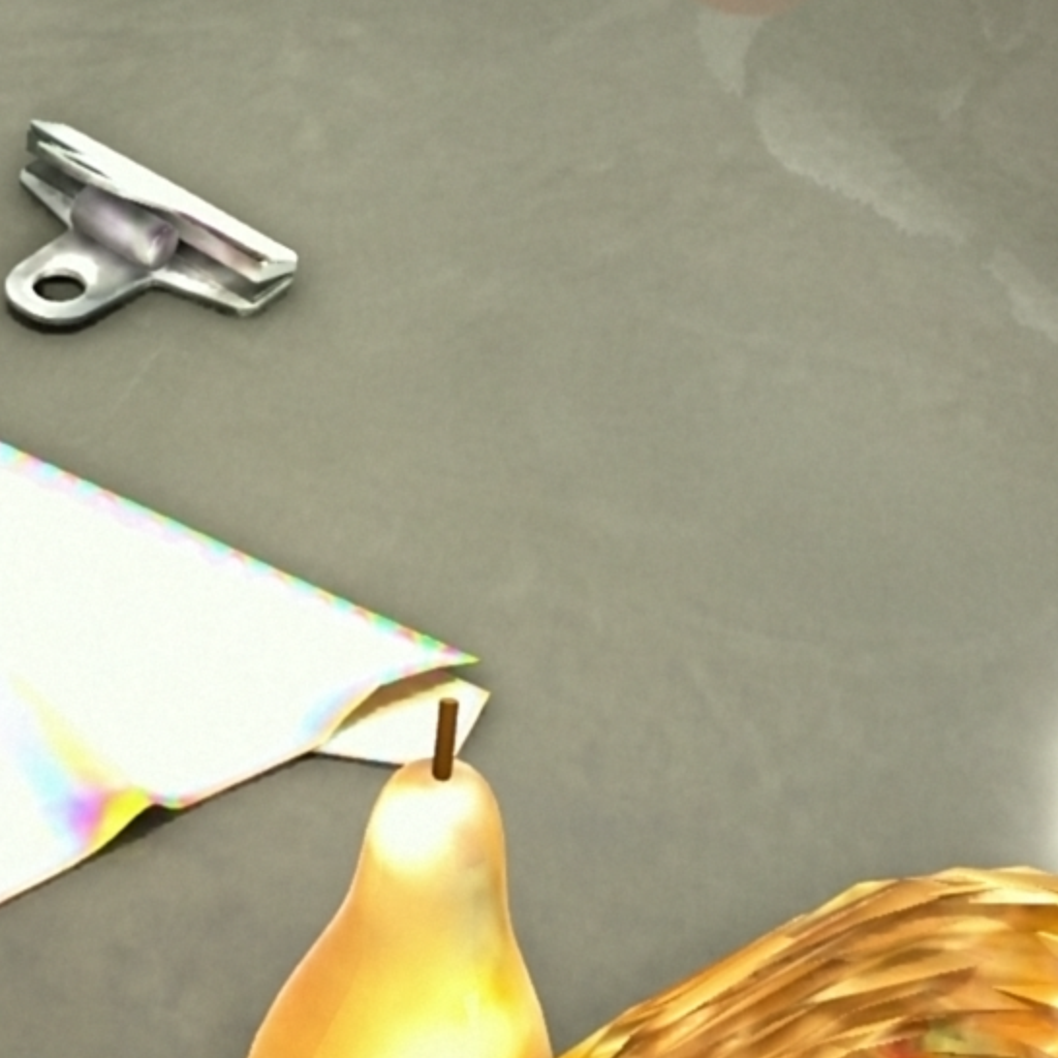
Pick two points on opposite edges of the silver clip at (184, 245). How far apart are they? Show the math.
True span: about 6.9 cm
Edge pixels: (62, 225), (296, 264)
Span in the image = sqrt((296 - 62)^2 + (264 - 225)^2) = 237 px
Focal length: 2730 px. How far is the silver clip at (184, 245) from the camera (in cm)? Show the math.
Distance from the camera = focal length * true span / span in the image = 2730 * 6.9 / 237 = 79.5 cm
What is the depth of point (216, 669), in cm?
66.4
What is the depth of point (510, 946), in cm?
53.9
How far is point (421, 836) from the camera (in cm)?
52.2
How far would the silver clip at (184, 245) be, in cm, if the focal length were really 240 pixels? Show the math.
Distance from the camera = focal length * true span / span in the image = 240 * 6.9 / 237 = 7.0 cm
